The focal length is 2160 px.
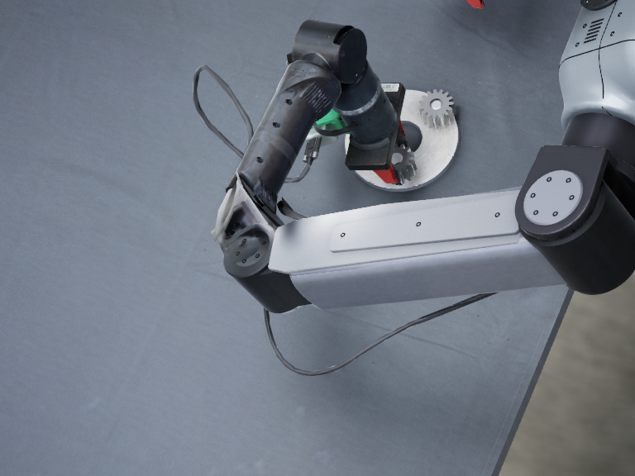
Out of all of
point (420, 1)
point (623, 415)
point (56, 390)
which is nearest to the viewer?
point (56, 390)

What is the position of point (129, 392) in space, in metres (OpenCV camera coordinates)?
(-0.218, 0.179, 2.500)

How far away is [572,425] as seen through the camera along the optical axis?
10.987ft

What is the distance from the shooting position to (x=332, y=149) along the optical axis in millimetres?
2605

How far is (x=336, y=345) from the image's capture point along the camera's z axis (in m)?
2.481

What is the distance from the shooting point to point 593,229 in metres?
1.952

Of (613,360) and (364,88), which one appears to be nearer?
(364,88)

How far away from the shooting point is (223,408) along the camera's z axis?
246.9cm

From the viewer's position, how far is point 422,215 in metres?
2.065

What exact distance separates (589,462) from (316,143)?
1052mm

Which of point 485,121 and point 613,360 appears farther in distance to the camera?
point 613,360

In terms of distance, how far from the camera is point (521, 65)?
261.4 cm

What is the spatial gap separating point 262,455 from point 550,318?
361 mm

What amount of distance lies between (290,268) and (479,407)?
390 millimetres

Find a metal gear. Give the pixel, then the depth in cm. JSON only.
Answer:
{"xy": [427, 110], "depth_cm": 256.8}

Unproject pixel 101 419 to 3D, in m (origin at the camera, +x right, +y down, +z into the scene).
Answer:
(-0.249, 0.209, 2.490)

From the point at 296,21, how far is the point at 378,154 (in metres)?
0.331

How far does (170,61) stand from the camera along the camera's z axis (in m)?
2.706
